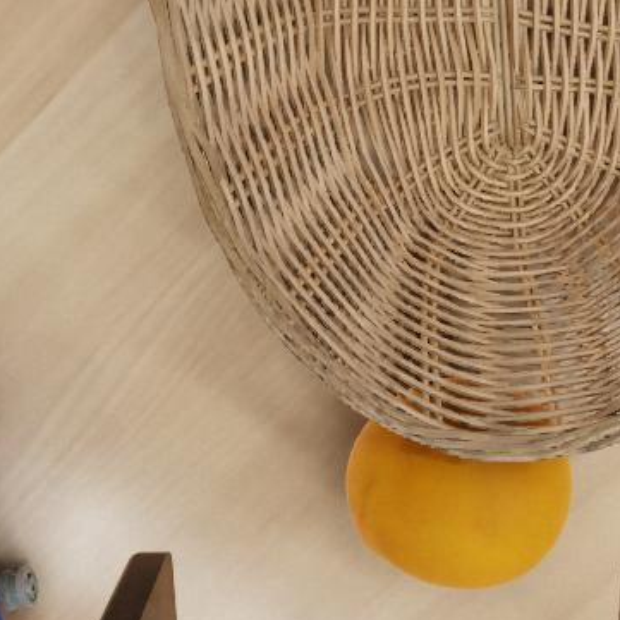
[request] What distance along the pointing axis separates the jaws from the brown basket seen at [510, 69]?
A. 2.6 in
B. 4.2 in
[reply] B
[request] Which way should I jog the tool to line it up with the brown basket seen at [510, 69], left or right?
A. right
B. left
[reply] A
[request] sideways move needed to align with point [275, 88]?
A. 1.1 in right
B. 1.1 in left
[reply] B
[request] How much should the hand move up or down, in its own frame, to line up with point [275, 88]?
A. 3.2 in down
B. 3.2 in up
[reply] B
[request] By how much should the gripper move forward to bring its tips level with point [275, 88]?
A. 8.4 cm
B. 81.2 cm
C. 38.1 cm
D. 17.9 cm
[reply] A
